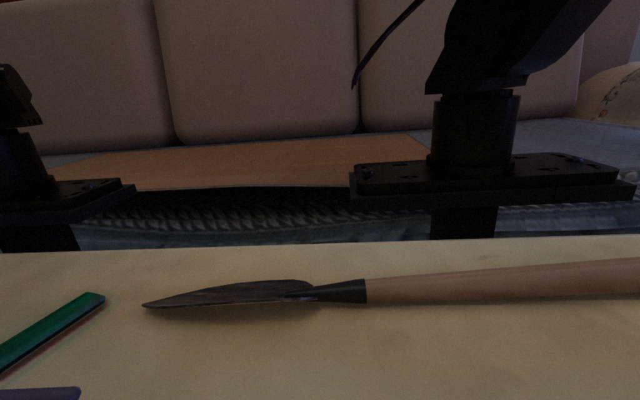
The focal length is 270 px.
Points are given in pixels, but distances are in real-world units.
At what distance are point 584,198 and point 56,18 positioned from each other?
1467mm

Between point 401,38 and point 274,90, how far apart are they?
43.9 cm

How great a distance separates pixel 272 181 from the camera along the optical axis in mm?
420

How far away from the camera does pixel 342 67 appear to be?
90.0cm

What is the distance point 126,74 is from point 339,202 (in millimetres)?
990

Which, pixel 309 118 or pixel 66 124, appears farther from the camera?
pixel 66 124

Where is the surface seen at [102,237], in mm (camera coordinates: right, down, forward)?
(-356, 62, 449)

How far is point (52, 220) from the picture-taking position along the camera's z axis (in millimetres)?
253

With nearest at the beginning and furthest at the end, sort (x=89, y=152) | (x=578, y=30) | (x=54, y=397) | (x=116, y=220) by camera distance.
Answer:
(x=54, y=397) < (x=578, y=30) < (x=116, y=220) < (x=89, y=152)

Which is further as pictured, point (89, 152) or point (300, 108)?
point (89, 152)

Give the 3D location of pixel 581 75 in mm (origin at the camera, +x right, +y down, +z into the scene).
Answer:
(928, -443, 972)

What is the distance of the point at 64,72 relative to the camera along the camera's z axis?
0.977m

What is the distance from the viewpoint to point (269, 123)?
95.1 centimetres

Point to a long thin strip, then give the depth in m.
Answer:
(40, 337), 0.105 m

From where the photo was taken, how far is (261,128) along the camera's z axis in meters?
0.960

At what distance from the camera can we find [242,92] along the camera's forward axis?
0.937m

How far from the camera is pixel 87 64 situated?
96.4 centimetres

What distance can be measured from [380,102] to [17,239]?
0.889 meters
